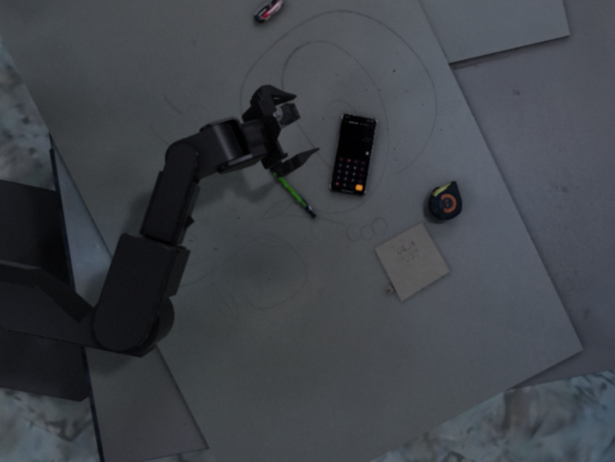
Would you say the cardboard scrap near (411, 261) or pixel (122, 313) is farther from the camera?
Of the cardboard scrap near (411, 261) and pixel (122, 313), the one sitting further away is the cardboard scrap near (411, 261).

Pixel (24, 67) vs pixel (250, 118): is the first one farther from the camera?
Yes

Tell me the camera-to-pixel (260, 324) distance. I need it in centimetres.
In camera coordinates, pixel (260, 324) has a depth of 96.0cm.

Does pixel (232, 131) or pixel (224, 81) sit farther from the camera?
Of pixel (232, 131) and pixel (224, 81), the one farther from the camera is pixel (224, 81).

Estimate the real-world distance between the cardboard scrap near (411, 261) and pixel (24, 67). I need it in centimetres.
The Euclidean distance from the cardboard scrap near (411, 261) to pixel (24, 67) measures 87.7cm.

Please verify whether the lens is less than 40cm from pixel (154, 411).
No

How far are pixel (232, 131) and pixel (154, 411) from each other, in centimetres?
Measured in 3D, the distance from pixel (232, 131) to pixel (154, 411) is 59.1cm.

